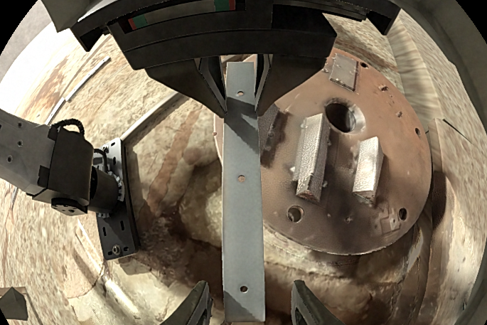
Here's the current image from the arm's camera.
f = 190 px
**Figure out the three-component gripper-frame offset to the silver perforated strip at (244, 160).**
left 4 mm, then up 56 mm, then forward 45 mm

**Where does the spot at (286, 214) sit, left or right, with respect to the gripper?**
right

**How far does the spot at (208, 239) sit to either side of the jaws?**
left 55 mm

